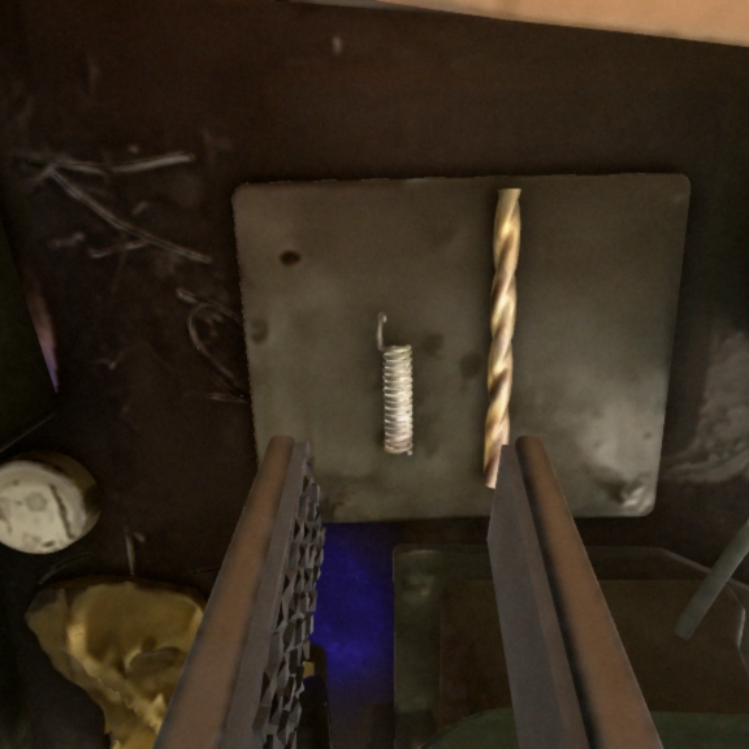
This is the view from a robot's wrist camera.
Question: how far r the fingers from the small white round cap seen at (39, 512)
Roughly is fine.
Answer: Approx. 23cm

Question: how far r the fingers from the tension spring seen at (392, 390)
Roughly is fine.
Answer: Approx. 13cm

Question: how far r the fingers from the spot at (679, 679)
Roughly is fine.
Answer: Approx. 19cm

